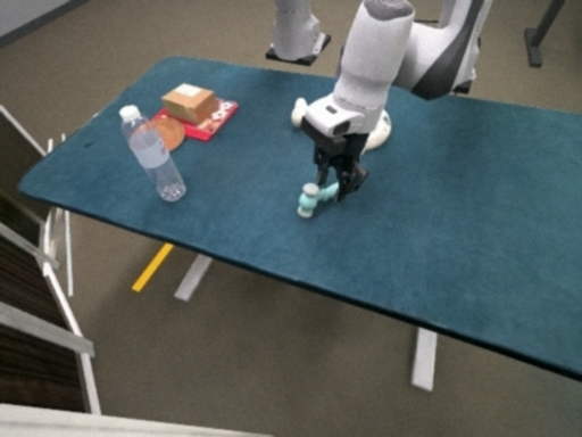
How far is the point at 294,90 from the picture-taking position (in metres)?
0.946

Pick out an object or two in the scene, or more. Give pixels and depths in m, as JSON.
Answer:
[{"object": "brown cardboard box", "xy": [186, 107], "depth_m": 0.819}, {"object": "clear water bottle", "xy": [161, 170], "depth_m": 0.627}, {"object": "mint green toy hammer", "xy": [312, 196], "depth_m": 0.600}]

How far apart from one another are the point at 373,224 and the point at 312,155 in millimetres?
250

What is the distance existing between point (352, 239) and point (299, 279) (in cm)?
13.9

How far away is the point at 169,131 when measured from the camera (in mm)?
843

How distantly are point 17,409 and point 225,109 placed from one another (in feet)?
2.803

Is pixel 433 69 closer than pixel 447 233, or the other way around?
pixel 433 69

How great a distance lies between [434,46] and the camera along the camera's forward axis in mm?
456

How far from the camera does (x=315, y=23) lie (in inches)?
40.24

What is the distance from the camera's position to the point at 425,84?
18.91 inches

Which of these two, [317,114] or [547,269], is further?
[547,269]

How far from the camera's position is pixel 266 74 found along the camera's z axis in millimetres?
1013

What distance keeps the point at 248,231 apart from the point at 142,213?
254 mm

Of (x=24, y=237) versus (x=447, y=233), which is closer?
(x=447, y=233)

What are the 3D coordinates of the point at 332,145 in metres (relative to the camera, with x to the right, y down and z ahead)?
(0.066, -0.117, 0.482)

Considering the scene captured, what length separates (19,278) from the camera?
1.086 meters

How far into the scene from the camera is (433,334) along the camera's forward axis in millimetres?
1155

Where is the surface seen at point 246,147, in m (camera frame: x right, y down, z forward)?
(-0.119, -0.188, 0.800)
